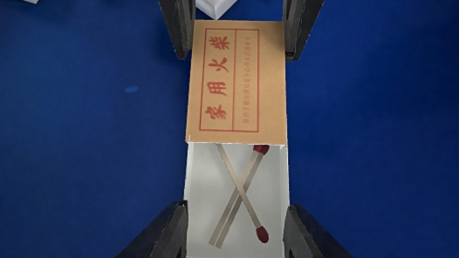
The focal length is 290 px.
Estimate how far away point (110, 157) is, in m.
0.151
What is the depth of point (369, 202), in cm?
14.2
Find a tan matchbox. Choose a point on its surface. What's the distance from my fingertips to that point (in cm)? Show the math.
Where the fingertips would meet: pixel (235, 217), depth ≈ 9.7 cm
Tan matchbox: pixel (235, 57), depth ≈ 11.1 cm
Ahead = object depth - fingertip depth = 11.1 - 9.7 = 1.4 cm
Right of the fingertips ≈ 0.0 cm
Down from the fingertips ≈ -5.7 cm
Distance = √(ahead² + right² + down²) = √(1.4² + 0.0² + (-5.7)²) = 5.9 cm
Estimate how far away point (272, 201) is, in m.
0.106
